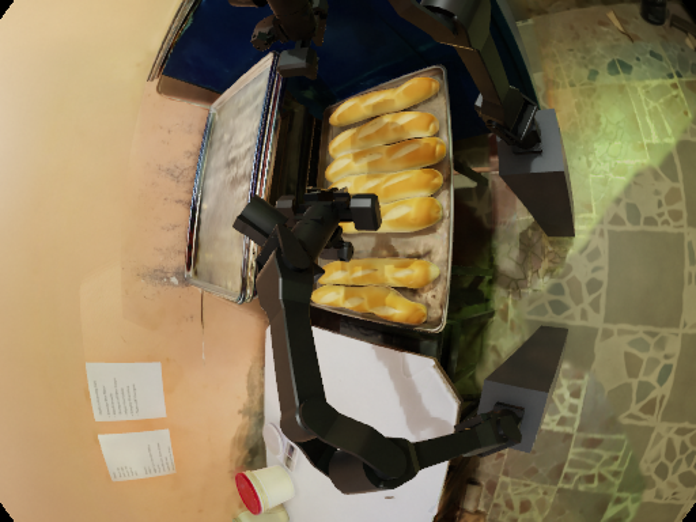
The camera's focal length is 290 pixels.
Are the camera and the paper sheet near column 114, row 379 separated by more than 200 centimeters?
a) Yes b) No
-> b) No
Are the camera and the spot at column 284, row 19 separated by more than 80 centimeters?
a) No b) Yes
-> a) No
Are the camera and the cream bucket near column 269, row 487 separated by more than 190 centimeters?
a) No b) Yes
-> a) No
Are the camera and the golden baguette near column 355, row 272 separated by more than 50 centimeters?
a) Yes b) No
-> a) Yes
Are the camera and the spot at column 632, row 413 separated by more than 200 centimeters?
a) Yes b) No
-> b) No
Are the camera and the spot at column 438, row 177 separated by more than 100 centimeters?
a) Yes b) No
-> b) No
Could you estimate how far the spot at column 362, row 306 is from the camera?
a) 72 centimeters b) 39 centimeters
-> a) 72 centimeters
